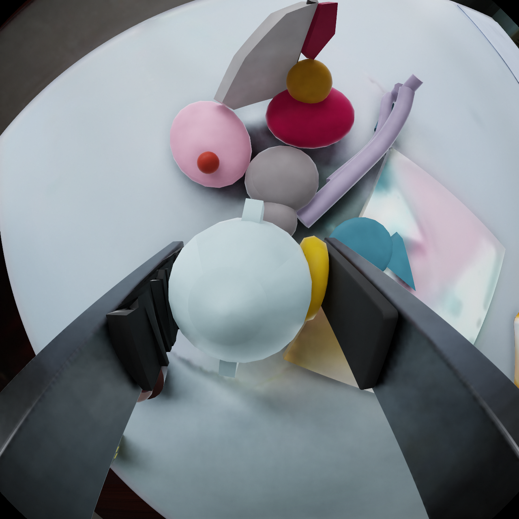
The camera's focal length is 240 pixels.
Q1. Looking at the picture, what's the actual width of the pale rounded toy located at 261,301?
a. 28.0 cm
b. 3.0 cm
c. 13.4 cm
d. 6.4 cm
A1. b. 3.0 cm

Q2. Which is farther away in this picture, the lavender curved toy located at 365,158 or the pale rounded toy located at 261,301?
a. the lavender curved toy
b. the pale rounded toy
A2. a. the lavender curved toy

